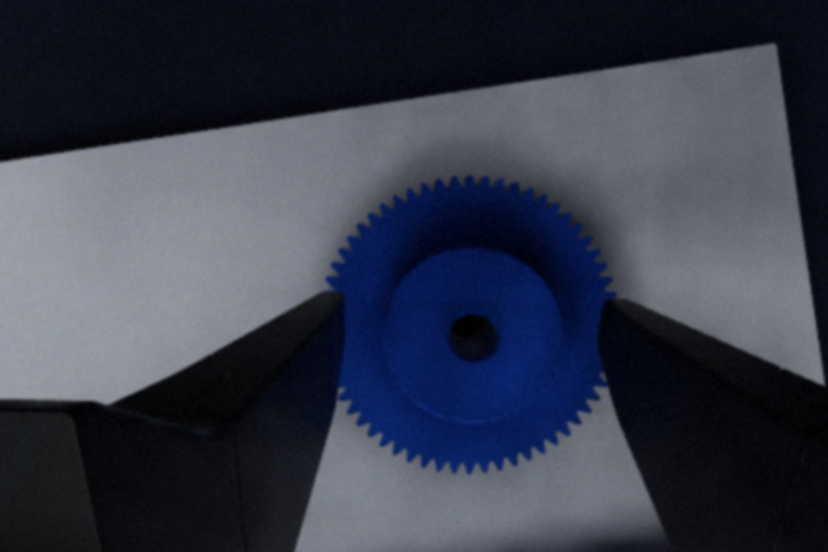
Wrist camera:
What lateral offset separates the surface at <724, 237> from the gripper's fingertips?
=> 0.058 m to the right
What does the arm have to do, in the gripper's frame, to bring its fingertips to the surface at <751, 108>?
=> 0.064 m to the right, then 0.035 m up, then 0.035 m forward
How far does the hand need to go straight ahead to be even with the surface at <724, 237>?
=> 0.025 m
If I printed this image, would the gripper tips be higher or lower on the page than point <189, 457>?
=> higher
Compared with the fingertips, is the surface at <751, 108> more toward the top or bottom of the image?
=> top
